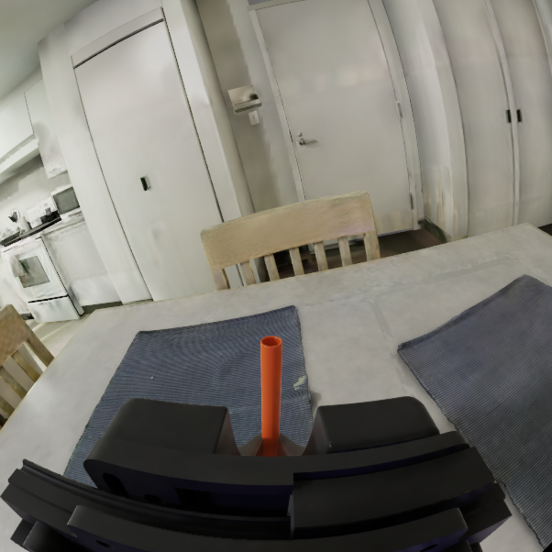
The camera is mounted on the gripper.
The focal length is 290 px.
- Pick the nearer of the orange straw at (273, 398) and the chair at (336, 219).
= orange straw
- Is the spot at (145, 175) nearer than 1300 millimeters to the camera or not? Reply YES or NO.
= NO.
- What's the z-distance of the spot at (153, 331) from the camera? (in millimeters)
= 543
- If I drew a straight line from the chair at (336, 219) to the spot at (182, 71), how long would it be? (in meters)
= 1.445
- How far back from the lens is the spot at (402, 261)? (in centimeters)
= 57.2
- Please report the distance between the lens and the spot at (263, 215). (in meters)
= 0.667
